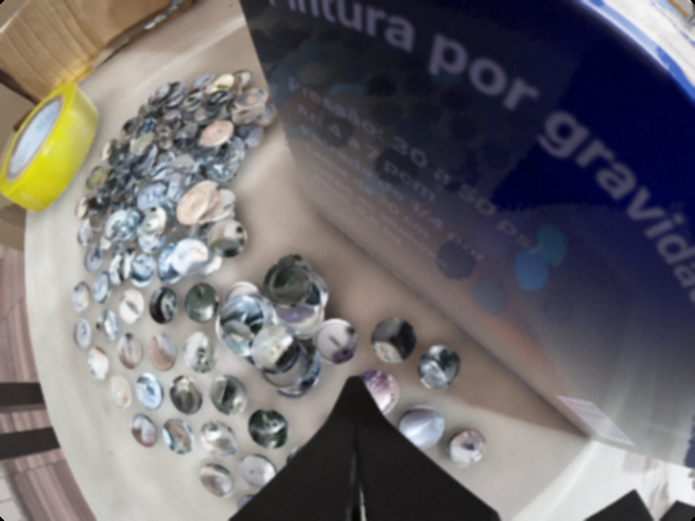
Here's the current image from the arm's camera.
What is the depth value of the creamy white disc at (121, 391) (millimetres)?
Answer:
around 125mm
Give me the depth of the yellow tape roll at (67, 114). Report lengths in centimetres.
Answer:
around 13.9cm
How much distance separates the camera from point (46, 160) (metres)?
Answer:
around 0.137m
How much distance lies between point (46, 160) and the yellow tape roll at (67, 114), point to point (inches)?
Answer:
around 1.6in
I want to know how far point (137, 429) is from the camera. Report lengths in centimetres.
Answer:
around 11.9cm
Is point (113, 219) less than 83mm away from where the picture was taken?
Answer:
no
